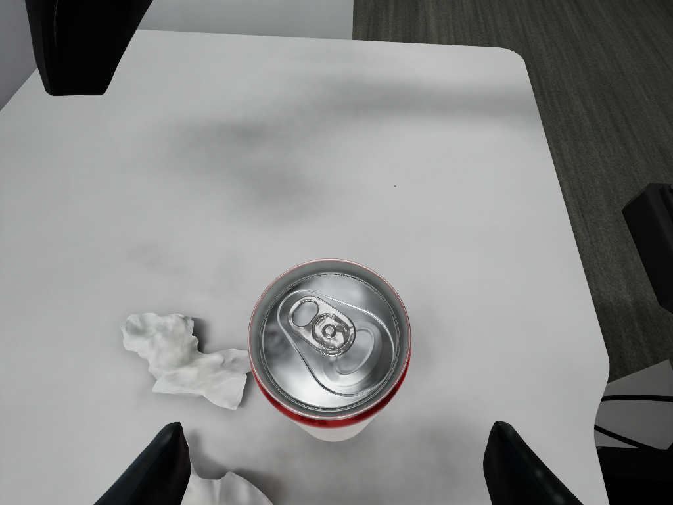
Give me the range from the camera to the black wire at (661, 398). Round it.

Maybe 35 centimeters.

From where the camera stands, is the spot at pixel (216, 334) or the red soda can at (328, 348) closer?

That's the red soda can at (328, 348).

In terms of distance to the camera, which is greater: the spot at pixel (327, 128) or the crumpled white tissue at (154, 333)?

The spot at pixel (327, 128) lies farther out.

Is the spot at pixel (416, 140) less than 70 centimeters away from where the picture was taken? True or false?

true

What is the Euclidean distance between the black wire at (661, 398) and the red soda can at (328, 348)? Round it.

The distance is about 43 centimeters.

